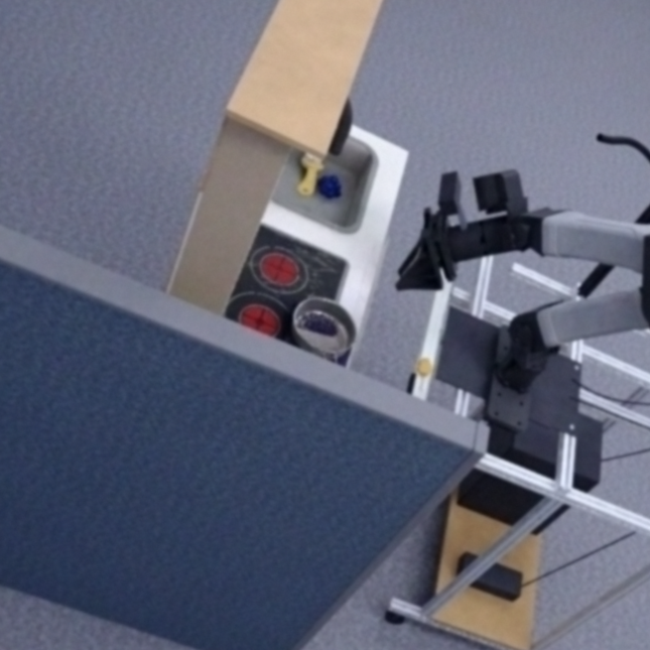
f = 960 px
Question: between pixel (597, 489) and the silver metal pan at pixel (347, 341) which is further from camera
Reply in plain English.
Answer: Pixel (597, 489) is further away.

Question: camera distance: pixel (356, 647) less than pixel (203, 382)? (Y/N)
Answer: N

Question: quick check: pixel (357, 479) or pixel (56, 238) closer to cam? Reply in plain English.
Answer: I'd say pixel (357, 479).

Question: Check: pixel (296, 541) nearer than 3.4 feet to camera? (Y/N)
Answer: N

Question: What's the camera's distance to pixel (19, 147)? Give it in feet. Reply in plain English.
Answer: Looks like 7.7 feet.

